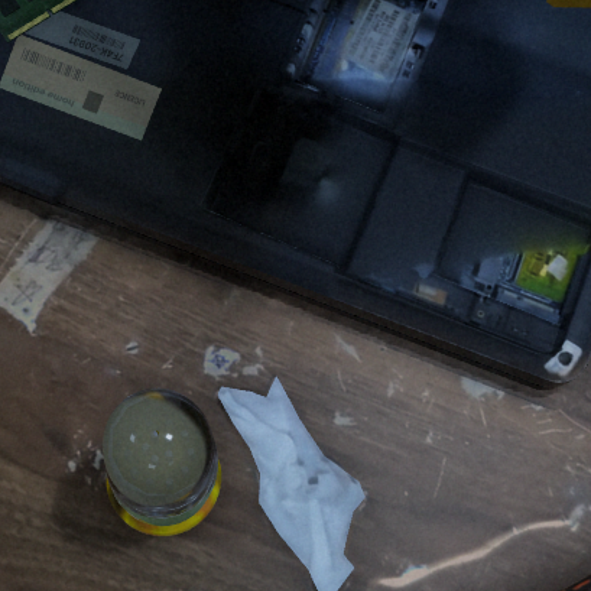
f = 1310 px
The distance from the camera to the green ram module at (15,0) is sixty-three centimetres.
The green ram module at (15,0) lies at a distance from the white crumpled tissue at (322,515) of about twenty-eight centimetres.
The spot at pixel (557,340) is at a depth of sixty-one centimetres.
From the lens, the spot at pixel (46,74) is about sixty-two centimetres away.
